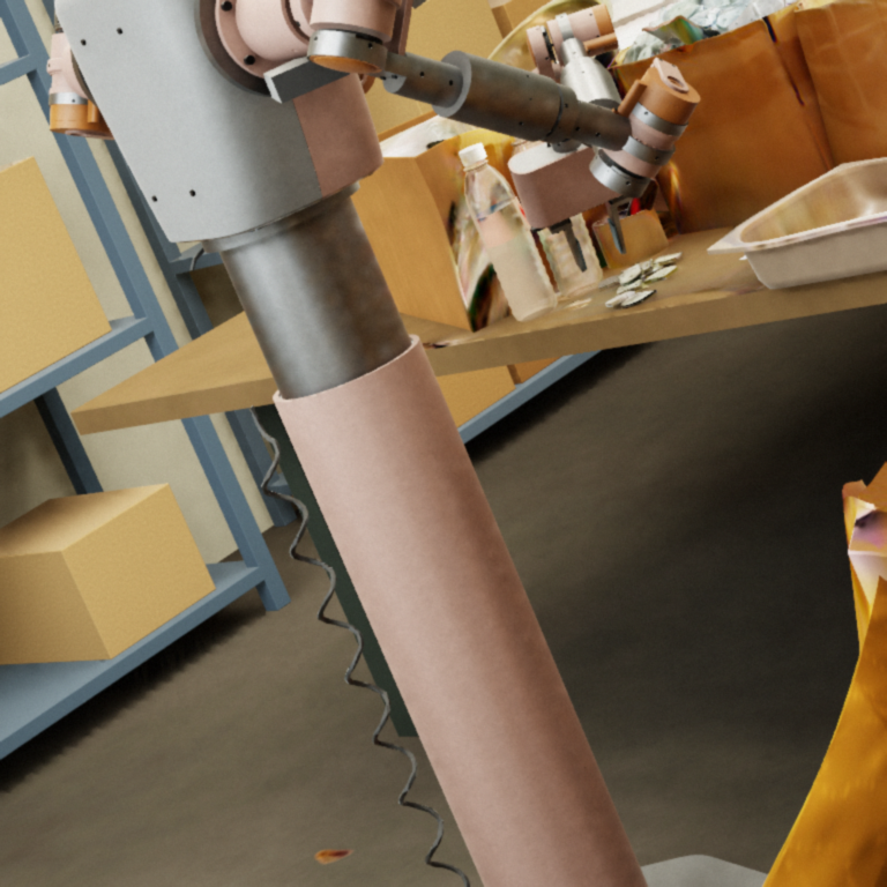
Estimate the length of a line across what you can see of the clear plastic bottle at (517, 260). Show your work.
Physical span ≈ 21.0 cm
Edges: (476, 162), (541, 317)
Span in the image = √((541 - 476)² + (317 - 162)²) = 168 px
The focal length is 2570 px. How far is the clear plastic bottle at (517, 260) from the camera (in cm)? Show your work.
Depth = focal length × physical span / span in the image = 2570 × 21.0 / 168 = 321.2 cm
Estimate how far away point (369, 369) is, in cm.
278.8
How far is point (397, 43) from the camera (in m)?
2.444
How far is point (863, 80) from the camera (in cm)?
299.2
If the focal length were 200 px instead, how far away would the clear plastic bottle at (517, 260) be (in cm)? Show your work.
Depth = focal length × physical span / span in the image = 200 × 21.0 / 168 = 25.0 cm
